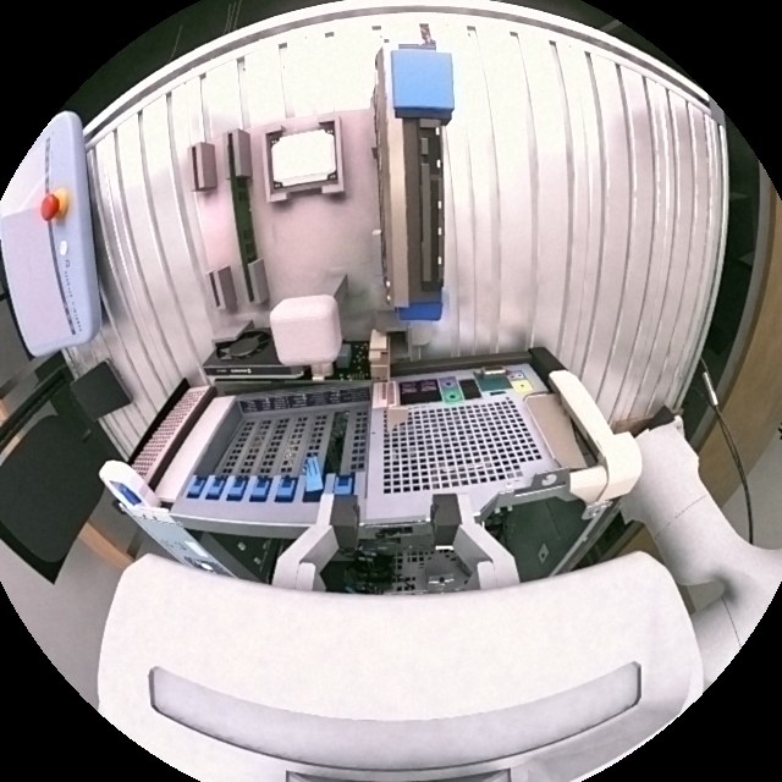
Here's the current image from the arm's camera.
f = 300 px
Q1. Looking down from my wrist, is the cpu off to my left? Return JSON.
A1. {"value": true}

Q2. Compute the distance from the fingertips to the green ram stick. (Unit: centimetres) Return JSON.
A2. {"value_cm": 23.2}

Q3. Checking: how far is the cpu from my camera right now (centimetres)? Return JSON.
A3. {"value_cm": 17.5}

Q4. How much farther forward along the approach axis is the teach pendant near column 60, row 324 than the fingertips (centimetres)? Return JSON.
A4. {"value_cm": 13.7}

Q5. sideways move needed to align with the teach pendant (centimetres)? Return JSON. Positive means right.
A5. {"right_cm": -41.6}

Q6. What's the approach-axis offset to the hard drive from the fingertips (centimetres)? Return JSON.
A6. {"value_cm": 2.3}

